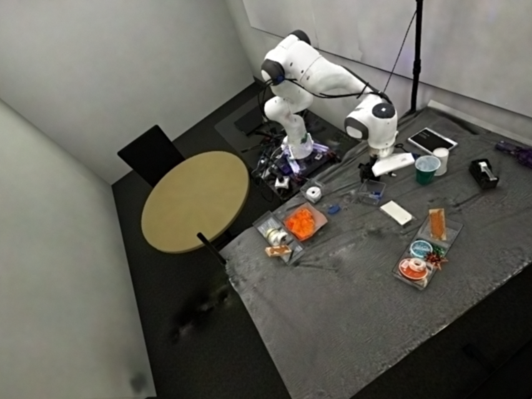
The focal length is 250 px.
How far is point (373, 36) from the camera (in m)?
1.538
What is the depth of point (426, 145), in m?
1.338
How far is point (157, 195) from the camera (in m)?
2.032
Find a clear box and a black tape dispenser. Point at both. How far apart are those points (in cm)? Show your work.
Clear box: at (453, 231), depth: about 108.5 cm
Black tape dispenser: at (484, 167), depth: about 111.9 cm
Gap in the image plane: about 33.5 cm
Depth gap = 111.9 - 108.5 = 3.4 cm
Total distance = sqrt(gap in the image plane^2 + depth gap^2) = sqrt(33.5^2 + 3.4^2) = 33.7 cm
